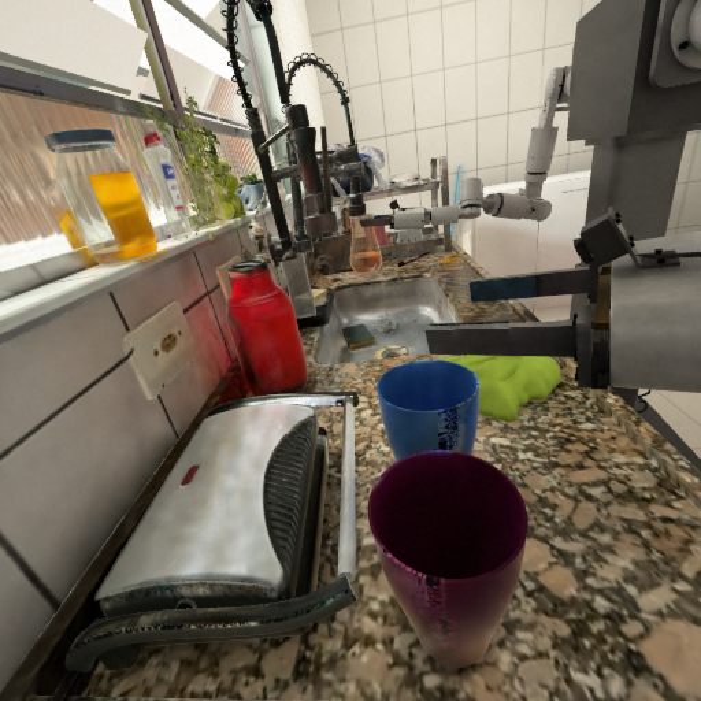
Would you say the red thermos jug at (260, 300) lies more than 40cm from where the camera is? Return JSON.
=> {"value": true}
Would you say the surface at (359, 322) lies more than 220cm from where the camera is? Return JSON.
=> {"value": false}
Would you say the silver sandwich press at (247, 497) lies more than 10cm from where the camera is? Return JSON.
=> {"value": true}
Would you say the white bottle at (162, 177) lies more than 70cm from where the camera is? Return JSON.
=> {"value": false}
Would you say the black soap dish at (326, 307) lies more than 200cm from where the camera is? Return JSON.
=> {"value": false}
